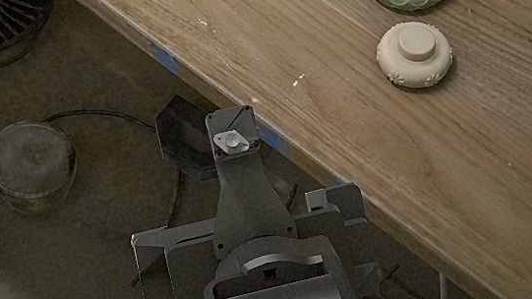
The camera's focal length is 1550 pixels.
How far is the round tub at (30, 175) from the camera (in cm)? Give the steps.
Real span ≈ 12.3 cm
Edges: (0, 131), (65, 197)
Span in pixels = √((65 − 0)² + (197 − 131)²) = 93 px
Distance from the camera = focal length × real span ÷ span in pixels = 1550 × 12.3 ÷ 93 = 205.0 cm
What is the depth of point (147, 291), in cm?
89.4
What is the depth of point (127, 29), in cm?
114.4
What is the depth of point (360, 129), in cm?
107.4
